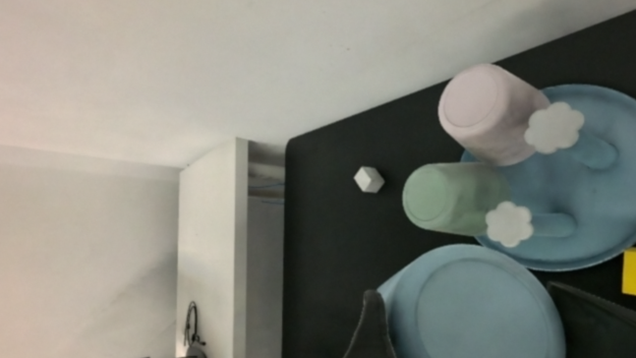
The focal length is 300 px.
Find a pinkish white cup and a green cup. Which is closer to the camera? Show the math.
Pinkish white cup: pixel (494, 93), depth ≈ 22.0 cm
Green cup: pixel (460, 193), depth ≈ 24.4 cm
Compare the depths: 22.0 < 24.4
Answer: pinkish white cup
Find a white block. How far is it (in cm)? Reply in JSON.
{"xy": [365, 178], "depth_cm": 47.2}
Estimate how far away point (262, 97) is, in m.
0.487
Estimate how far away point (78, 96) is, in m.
0.509
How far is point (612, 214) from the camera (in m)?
0.271
